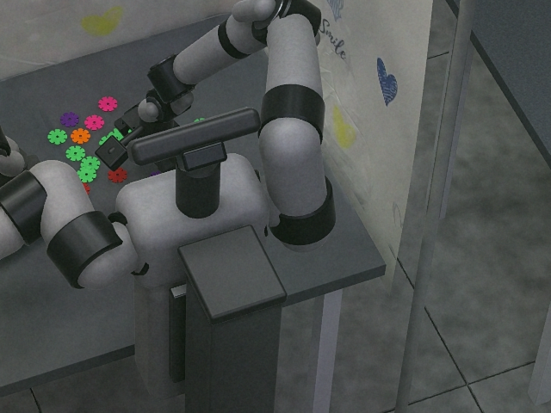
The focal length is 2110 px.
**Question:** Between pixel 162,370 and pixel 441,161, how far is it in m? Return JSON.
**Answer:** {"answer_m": 0.54}

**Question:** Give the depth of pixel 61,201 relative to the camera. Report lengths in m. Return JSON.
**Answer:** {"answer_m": 2.85}

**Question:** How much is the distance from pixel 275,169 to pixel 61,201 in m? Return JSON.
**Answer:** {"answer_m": 0.29}

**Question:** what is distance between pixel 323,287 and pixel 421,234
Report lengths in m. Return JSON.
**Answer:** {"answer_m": 1.01}

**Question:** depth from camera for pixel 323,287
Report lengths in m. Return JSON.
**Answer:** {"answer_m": 3.39}

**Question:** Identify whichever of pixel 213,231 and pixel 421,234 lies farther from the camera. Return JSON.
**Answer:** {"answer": "pixel 421,234"}

